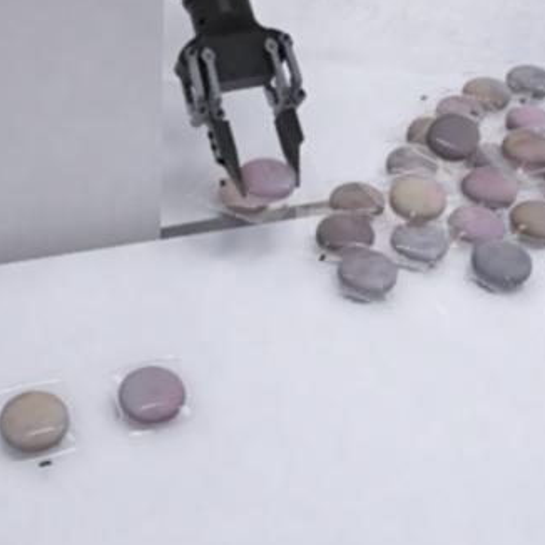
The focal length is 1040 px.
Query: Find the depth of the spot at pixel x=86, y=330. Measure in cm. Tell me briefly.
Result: Close to 74.9 cm.
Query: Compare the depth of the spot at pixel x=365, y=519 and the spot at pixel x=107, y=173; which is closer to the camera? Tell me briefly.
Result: The spot at pixel x=365, y=519, by the look of it.
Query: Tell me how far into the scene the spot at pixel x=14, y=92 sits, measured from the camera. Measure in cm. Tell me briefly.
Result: It's about 70.1 cm away.
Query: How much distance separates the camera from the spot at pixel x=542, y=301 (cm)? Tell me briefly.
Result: Estimated at 81.2 cm.
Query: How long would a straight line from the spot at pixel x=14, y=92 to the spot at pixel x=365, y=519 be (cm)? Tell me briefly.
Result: About 36.4 cm, straight-line.
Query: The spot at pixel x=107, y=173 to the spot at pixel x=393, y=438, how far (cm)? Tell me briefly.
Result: Estimated: 28.4 cm.
